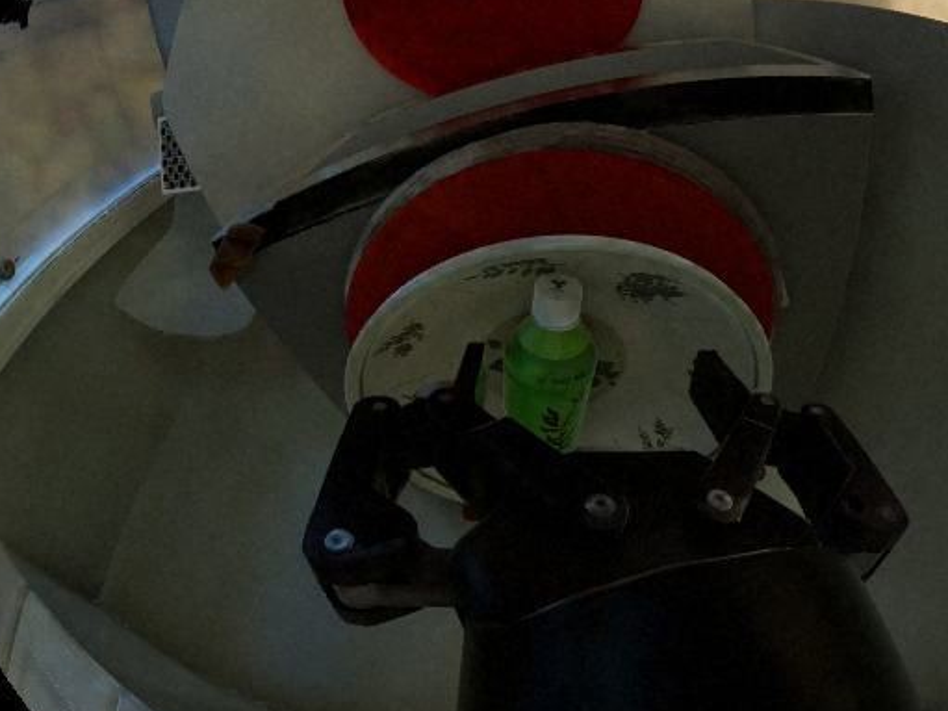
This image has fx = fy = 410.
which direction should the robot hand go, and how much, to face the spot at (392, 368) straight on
129 mm left and 73 mm down.
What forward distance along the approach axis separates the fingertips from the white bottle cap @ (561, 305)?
Close to 73 mm.
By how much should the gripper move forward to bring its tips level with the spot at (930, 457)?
About 10 mm.
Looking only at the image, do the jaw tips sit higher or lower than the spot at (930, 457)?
The jaw tips are higher in the image.
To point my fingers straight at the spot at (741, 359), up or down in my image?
Down.
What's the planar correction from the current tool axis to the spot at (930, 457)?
329 mm right and 99 mm down to line up with the spot at (930, 457).
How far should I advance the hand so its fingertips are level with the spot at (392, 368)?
The spot at (392, 368): 117 mm.
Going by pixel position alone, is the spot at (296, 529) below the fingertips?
Yes.
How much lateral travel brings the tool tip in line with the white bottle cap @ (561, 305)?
6 mm left or so.
